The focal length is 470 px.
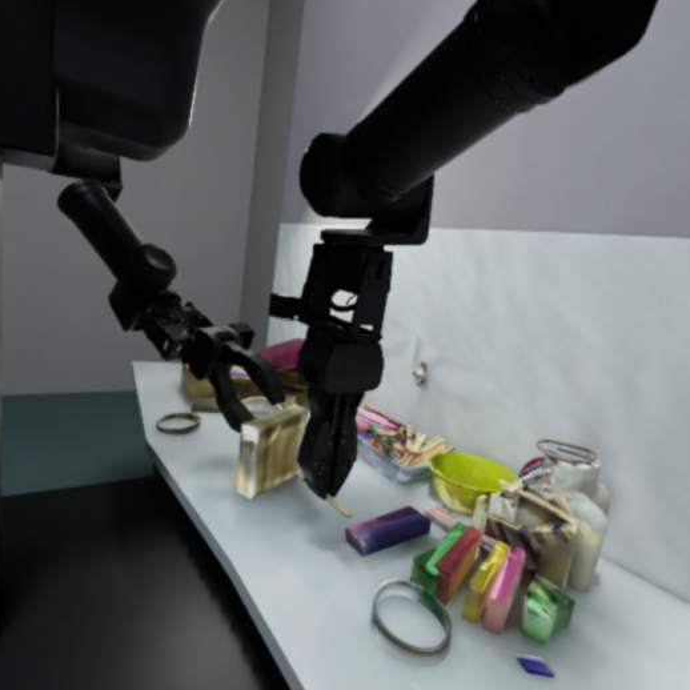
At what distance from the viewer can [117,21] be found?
0.430 m

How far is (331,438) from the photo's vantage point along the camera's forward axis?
52.5 cm

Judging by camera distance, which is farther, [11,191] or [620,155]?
[11,191]

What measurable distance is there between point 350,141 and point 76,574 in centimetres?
66.9

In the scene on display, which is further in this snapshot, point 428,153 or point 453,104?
point 428,153

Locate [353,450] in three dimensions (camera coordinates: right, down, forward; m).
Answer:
(0.010, 0.124, 0.551)

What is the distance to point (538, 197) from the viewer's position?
713mm

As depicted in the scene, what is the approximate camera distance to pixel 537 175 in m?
0.715

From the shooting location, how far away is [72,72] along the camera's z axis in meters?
0.421

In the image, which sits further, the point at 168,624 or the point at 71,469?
the point at 71,469

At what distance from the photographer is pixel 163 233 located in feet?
7.372

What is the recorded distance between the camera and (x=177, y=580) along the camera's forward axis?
2.185 ft

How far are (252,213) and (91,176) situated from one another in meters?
1.632

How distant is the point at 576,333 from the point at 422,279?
0.327m

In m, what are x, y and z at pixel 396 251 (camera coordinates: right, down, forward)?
(0.108, -0.199, 0.990)

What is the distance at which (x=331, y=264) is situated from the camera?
1.595 feet

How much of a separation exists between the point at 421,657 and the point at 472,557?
17.4 centimetres

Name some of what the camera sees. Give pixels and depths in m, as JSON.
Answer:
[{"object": "white translucent container", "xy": [584, 504], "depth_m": 0.569}, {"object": "grey tape roll", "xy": [414, 653], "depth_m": 0.427}]
